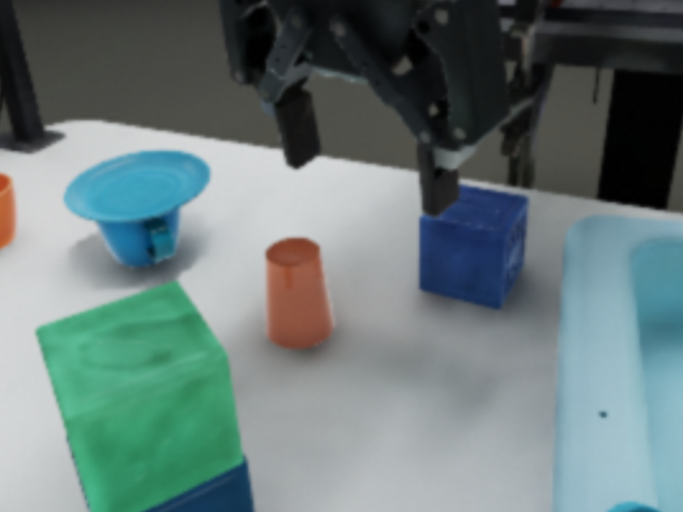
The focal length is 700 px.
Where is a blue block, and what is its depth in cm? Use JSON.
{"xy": [484, 270], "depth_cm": 42.1}
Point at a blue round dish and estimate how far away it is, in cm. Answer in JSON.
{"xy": [106, 195], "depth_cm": 48.3}
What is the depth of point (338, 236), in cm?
51.2
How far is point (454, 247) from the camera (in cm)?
42.3
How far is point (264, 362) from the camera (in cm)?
39.2
